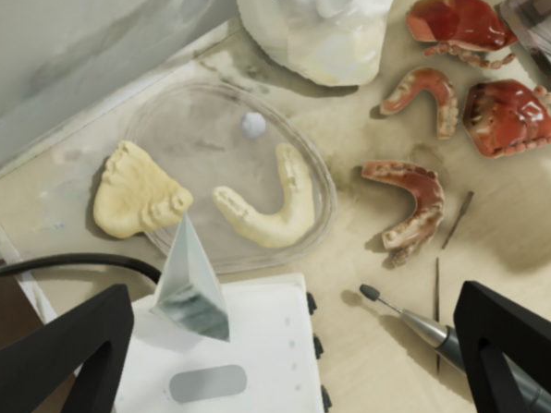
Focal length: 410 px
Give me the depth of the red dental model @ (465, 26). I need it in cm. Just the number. 27.2
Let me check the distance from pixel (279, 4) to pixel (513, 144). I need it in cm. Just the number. 17.9
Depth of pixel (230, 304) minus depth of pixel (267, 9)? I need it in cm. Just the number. -6.6
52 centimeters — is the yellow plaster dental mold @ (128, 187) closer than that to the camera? yes
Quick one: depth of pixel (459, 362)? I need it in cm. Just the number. 26.0
